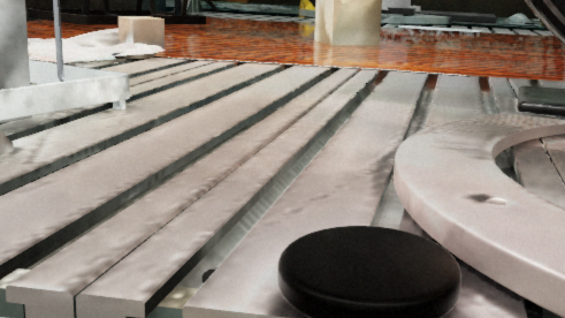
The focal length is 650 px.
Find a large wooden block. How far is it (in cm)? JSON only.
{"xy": [334, 15], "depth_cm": 72.2}
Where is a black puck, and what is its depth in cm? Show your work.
Position in the image: (323, 272)
Edge pixels: (277, 279), (461, 279)
Size in the image = 461 − 277 = 184 px
Real size ≈ 3.9 cm
Distance = focal length × real size / size in the image = 650 × 3.9 / 184 = 13.8 cm
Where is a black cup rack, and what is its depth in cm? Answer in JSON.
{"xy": [108, 16], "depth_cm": 80.3}
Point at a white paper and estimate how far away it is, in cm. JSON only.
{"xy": [108, 39], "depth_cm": 58.7}
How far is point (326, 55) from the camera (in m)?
0.621
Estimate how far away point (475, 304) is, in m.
0.142
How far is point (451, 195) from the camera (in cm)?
18.4
